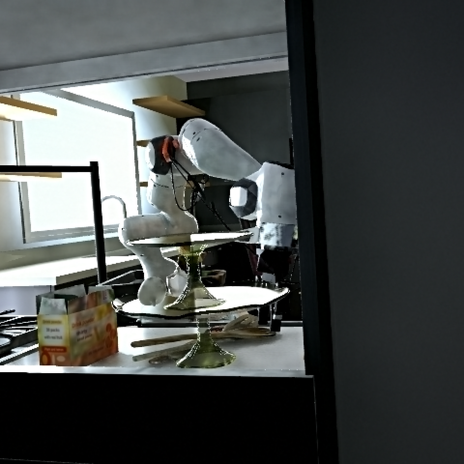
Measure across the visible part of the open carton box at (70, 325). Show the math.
True size: about 15.1 cm
Edges: (37, 328), (116, 323)
Size in pixels = sqrt((116 - 37)^2 + (328 - 323)^2) = 79 px
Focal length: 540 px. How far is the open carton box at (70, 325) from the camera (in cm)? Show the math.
Distance from the camera = focal length * true size / size in pixels = 540 * 15.1 / 79 = 103.2 cm
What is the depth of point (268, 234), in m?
1.09
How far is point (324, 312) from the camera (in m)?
0.56
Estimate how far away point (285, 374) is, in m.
0.54
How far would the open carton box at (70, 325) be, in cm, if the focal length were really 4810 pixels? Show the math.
Distance from the camera = focal length * true size / size in pixels = 4810 * 15.1 / 79 = 919.4 cm
